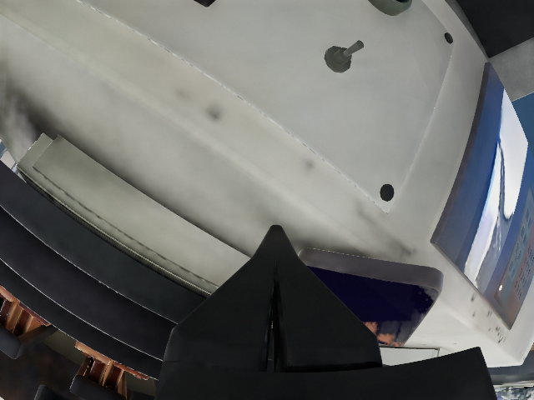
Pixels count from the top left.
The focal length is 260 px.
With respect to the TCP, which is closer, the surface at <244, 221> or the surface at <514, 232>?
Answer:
surface at <244, 221>
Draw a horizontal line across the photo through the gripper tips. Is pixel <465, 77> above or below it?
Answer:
above
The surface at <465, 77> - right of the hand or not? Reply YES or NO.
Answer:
YES
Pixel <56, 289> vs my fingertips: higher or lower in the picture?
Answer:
lower
